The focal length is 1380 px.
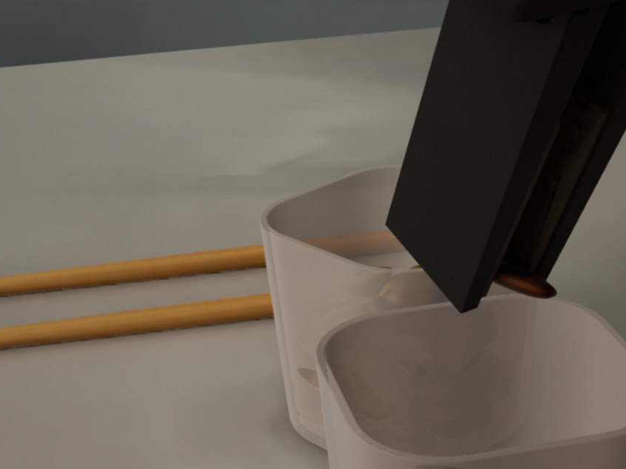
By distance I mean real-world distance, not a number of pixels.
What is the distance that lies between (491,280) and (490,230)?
1.8 centimetres

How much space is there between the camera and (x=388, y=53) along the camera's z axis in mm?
724

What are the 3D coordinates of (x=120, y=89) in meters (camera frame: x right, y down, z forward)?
(-0.096, -0.073, 0.687)

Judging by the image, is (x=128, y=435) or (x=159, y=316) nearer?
(x=128, y=435)

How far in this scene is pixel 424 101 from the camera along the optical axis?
0.250 meters

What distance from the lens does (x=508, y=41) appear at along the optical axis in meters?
0.225

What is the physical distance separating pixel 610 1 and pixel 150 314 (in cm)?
25.6

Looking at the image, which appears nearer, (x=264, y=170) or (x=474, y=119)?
(x=474, y=119)

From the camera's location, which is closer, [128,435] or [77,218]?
[128,435]

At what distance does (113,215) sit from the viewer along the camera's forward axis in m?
0.530

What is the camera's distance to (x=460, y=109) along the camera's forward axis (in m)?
0.242

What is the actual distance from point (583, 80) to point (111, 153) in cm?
37.9

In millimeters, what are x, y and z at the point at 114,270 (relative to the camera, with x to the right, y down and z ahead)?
(-68, 12, 468)

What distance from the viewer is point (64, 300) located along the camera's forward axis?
1.510 feet

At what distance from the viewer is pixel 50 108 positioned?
2.174ft

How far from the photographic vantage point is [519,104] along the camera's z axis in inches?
8.96
